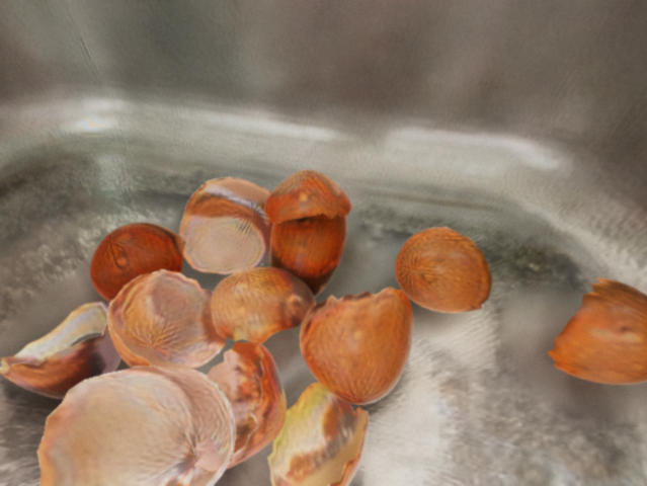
At what distance from the camera does the eggshell at 359,353 appear?
a: 42.8 cm b: 11.8 cm c: 22.5 cm
b
Is the spot at pixel 23,299 more distant from the camera than 30 cm?
a: Yes b: No
b
Which one is farther, camera-wise: the spot at pixel 240,355 or the spot at pixel 210,123?
a: the spot at pixel 210,123 b: the spot at pixel 240,355
a
Is the camera more than 8 cm away from the spot at pixel 380,189?
a: Yes b: No
a
Please verify whether the lens is less than 19 cm from the spot at pixel 277,300.
a: No b: Yes
b
How far back from the lens is the spot at pixel 401,293?
a: 13.5 cm b: 26.1 cm
a
